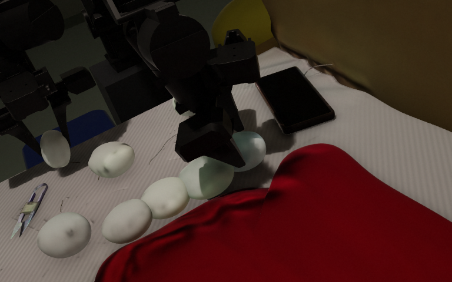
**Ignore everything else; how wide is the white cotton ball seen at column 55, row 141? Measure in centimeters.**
4.0 centimetres

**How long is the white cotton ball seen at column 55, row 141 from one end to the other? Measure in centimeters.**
5.8 centimetres

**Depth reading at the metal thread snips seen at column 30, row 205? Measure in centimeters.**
63.4 centimetres

